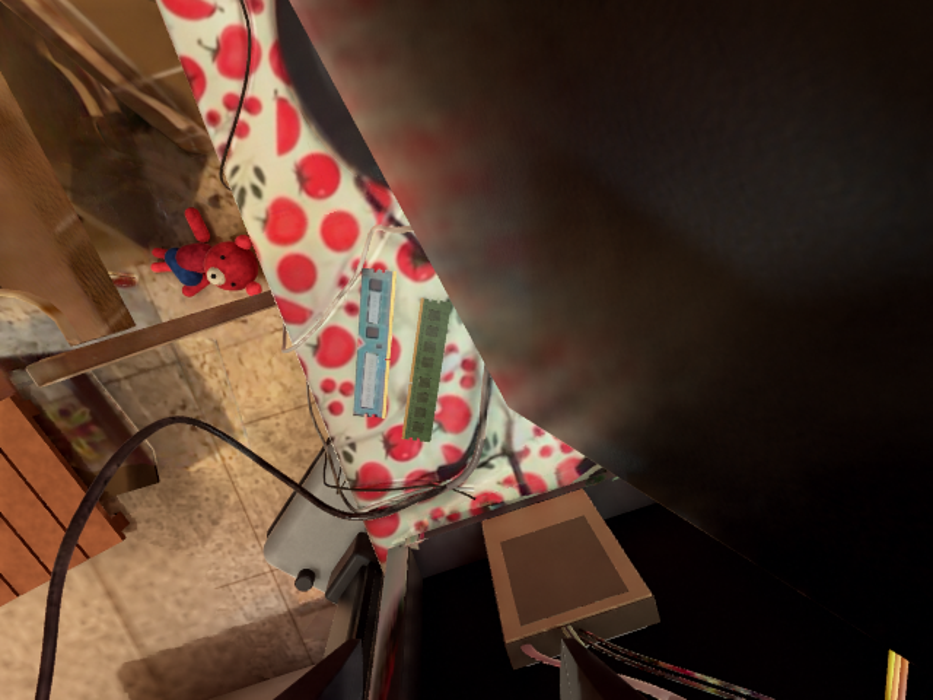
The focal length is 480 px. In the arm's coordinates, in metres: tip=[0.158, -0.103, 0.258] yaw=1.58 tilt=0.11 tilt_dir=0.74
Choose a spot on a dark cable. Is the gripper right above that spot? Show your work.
Dark cable: at (51, 630)
Spot straight below the gripper: (437, 355)
Offset right in the picture ≈ -0.250 m
Offset up in the picture ≈ -0.147 m
Picture right, in the arm's axes = (cos(yaw), sin(yaw)) = (cos(1.58), sin(1.58)) = (-0.009, 1.000)
Picture up, in the arm's axes = (-sin(yaw), cos(yaw)) = (-1.000, -0.009)
Move = offset right × picture right + offset up × picture up = -0.250 × (-0.009, 1.000) + (-0.147) × (-1.000, -0.009) = (0.149, -0.249) m
Goal = tip + move = (0.158, -0.103) + (0.149, -0.249) = (0.307, -0.352) m
Length of the move = √(0.149² + (-0.249)²) = 0.290 m
Lined up (within 0.02 m)? 0.290 ≥ 0.02, so no
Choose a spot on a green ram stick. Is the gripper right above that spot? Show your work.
Green ram stick: at (422, 398)
Spot straight below the gripper: (437, 355)
Offset right in the picture ≈ -0.014 m
Offset up in the picture ≈ -0.039 m
Picture right, in the arm's axes = (cos(yaw), sin(yaw)) = (cos(1.58), sin(1.58)) = (-0.009, 1.000)
Picture up, in the arm's axes = (-sin(yaw), cos(yaw)) = (-1.000, -0.009)
Move = offset right × picture right + offset up × picture up = -0.014 × (-0.009, 1.000) + (-0.039) × (-1.000, -0.009) = (0.039, -0.014) m
Goal = tip + move = (0.158, -0.103) + (0.039, -0.014) = (0.197, -0.117) m
Length of the move = √(0.039² + (-0.014)²) = 0.041 m
Lined up (within 0.02 m)? 0.041 ≥ 0.02, so no
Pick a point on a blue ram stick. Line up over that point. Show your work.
Blue ram stick: at (375, 362)
Spot straight below the gripper: (437, 355)
Offset right in the picture ≈ -0.054 m
Offset up in the picture ≈ -0.005 m
Picture right, in the arm's axes = (cos(yaw), sin(yaw)) = (cos(1.58), sin(1.58)) = (-0.009, 1.000)
Picture up, in the arm's axes = (-sin(yaw), cos(yaw)) = (-1.000, -0.009)
Move = offset right × picture right + offset up × picture up = -0.054 × (-0.009, 1.000) + (-0.005) × (-1.000, -0.009) = (0.005, -0.054) m
Goal = tip + move = (0.158, -0.103) + (0.005, -0.054) = (0.163, -0.157) m
Length of the move = √(0.005² + (-0.054)²) = 0.054 m
Lined up before the move (within 0.02 m)? 0.054 ≥ 0.02, so no
